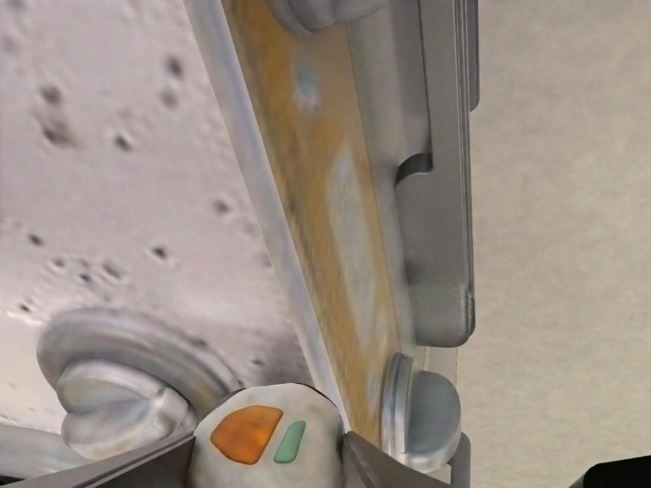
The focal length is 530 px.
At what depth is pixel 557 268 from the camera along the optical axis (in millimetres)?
847

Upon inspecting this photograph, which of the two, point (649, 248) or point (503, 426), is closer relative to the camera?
point (649, 248)

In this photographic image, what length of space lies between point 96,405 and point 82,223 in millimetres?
50

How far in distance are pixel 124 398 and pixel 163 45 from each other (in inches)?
3.24

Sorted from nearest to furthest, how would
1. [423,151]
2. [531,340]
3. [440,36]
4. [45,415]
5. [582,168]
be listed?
[45,415] < [440,36] < [423,151] < [582,168] < [531,340]

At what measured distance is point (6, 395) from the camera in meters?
0.163

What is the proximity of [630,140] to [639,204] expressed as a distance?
0.107m

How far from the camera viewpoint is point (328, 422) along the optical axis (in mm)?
102

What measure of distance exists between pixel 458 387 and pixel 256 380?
1058 millimetres

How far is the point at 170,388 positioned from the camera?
0.122 meters

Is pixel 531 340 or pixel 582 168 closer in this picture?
pixel 582 168

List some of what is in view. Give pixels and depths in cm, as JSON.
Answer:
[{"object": "panel knob", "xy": [438, 412], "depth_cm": 22.8}]

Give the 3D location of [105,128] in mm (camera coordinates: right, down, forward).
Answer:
(-36, -19, 86)

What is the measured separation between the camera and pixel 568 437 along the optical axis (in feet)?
3.726

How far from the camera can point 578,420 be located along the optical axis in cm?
109.0

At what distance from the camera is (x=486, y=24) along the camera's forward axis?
2.078ft

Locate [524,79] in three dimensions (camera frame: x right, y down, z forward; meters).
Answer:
(0.248, -0.206, 0.665)

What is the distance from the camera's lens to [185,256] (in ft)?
0.336
